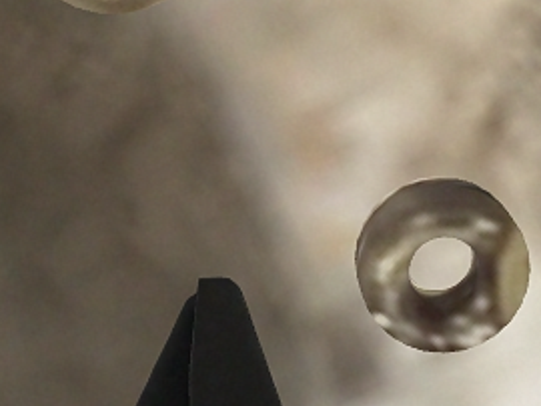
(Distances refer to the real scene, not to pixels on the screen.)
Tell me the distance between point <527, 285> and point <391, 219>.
I get 0.03 metres.

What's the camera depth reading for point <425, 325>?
0.29 metres, roughly.

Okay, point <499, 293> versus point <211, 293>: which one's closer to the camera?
It's point <211, 293>.

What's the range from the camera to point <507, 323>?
About 0.29 metres from the camera.

